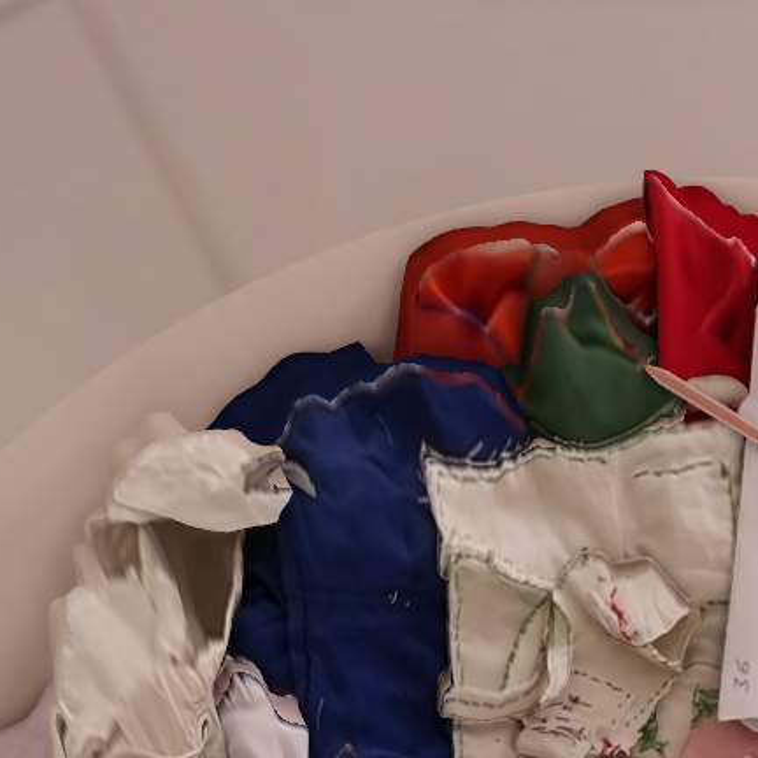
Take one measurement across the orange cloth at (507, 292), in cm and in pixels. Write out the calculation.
True size: about 12.7 cm
Edges: (398, 311), (655, 267)
Size in pixels = sqrt((655 - 398)^2 + (311 - 267)^2) = 261 px
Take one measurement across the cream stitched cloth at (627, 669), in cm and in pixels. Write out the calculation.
True size: about 6.4 cm
Edges: (545, 647), (673, 682)
Size in pixels = sqrt((673 - 545)^2 + (682 - 647)^2) = 133 px
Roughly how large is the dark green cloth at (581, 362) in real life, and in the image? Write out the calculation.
True size: about 8.2 cm
Edges: (549, 293), (618, 440)
Size in pixels = sqrt((618 - 549)^2 + (440 - 293)^2) = 162 px
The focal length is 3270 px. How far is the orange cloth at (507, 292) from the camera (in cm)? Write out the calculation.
Distance from the camera = focal length * true size / size in pixels = 3270 * 12.7 / 261 = 159.1 cm
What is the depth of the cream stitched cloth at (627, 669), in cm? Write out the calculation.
Distance from the camera = focal length * true size / size in pixels = 3270 * 6.4 / 133 = 157.4 cm
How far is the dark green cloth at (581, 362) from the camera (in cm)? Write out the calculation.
Distance from the camera = focal length * true size / size in pixels = 3270 * 8.2 / 162 = 165.5 cm
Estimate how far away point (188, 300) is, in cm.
230.6
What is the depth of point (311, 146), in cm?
231.7
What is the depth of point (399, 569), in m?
1.532
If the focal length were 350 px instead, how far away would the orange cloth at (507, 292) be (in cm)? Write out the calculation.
Distance from the camera = focal length * true size / size in pixels = 350 * 12.7 / 261 = 17.0 cm
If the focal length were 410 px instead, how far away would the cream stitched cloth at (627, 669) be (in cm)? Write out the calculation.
Distance from the camera = focal length * true size / size in pixels = 410 * 6.4 / 133 = 19.7 cm
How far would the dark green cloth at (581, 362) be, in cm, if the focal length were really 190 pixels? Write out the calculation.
Distance from the camera = focal length * true size / size in pixels = 190 * 8.2 / 162 = 9.6 cm
